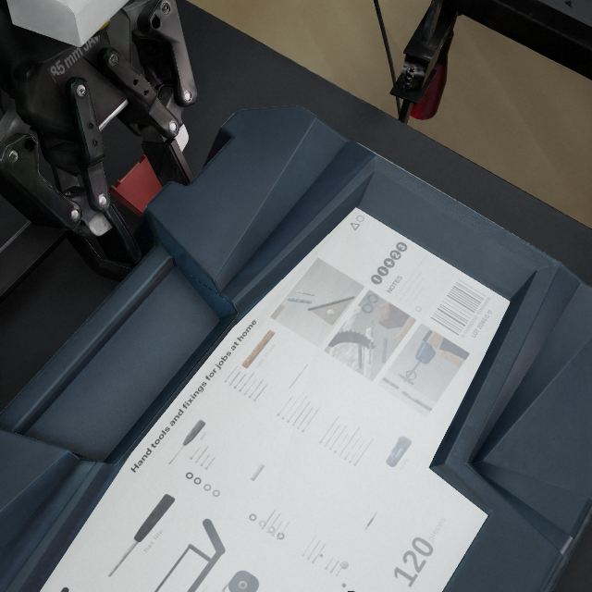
Q1. Is point column 370, row 126 further away from the camera than point column 108, row 48?
A1. yes

Q2. depth of point column 462, row 39 relative to point column 49, row 70, how much more
A2. by 1323 mm

Q3. Straight-line distance, point column 462, row 39 to point column 549, row 454?
A3. Roughly 1396 mm.

Q4. please estimate depth for point column 549, row 454
A4. The depth is 604 mm.

Q5. Estimate how far from the lens point column 61, row 163 is.
A5. Estimated at 622 mm.

Q6. From where this photo was taken, how far away is point column 380, row 482?
A6. Depth: 583 mm.

Q7. In three-dimensional space, how far apart are point column 61, row 163 and point column 370, row 126?
A7. That's roughly 258 mm.

